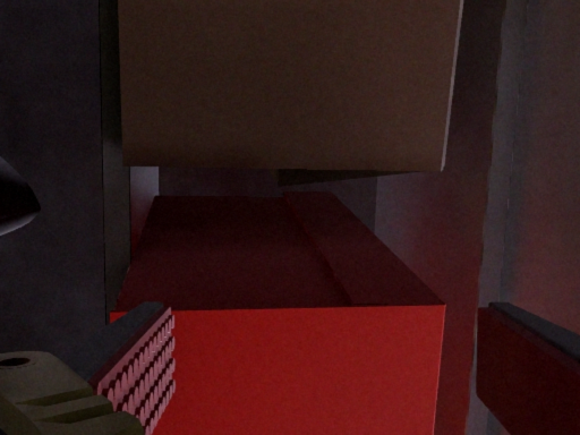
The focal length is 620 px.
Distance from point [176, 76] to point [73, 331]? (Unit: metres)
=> 0.355 metres
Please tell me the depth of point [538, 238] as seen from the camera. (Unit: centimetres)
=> 27.1 centimetres
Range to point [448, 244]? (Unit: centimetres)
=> 31.9 centimetres
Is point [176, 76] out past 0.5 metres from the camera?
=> no
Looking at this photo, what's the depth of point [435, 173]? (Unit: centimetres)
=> 33.7 centimetres
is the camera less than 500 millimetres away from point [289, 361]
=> yes
